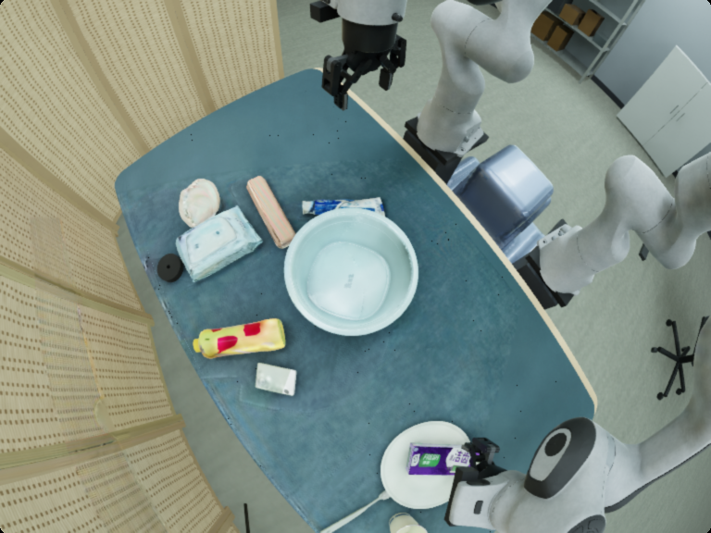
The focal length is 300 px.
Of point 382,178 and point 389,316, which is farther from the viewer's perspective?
point 382,178

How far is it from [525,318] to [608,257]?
0.25 m

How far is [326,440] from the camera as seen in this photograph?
54.3cm

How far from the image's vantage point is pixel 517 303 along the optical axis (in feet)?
2.19

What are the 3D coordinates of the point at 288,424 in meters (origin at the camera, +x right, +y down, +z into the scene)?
(-0.135, 0.319, 0.548)

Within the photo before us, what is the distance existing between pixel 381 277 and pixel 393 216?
0.517ft

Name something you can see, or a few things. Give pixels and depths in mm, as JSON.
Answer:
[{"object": "pale blue-green basin", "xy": [351, 258], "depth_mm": 666}, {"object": "small rectangular block", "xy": [277, 380], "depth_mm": 556}, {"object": "pink toothbrush case", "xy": [254, 186], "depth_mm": 683}, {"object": "light blue wet wipes pack", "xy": [205, 242], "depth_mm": 599}]

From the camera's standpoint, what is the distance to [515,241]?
1.12 meters

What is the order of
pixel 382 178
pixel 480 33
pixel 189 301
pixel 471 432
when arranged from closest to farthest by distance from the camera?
pixel 480 33 → pixel 471 432 → pixel 189 301 → pixel 382 178

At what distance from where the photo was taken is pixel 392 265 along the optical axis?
0.65m

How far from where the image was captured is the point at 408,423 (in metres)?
0.56

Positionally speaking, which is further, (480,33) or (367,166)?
(367,166)

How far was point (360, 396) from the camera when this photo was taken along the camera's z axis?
0.58 metres

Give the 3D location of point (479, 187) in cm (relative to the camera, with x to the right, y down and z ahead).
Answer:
(35.6, -22.8, 80.8)

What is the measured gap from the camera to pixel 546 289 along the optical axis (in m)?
0.69

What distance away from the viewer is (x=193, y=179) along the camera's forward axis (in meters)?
0.71

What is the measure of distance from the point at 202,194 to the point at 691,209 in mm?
915

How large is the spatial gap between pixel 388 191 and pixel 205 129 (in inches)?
22.77
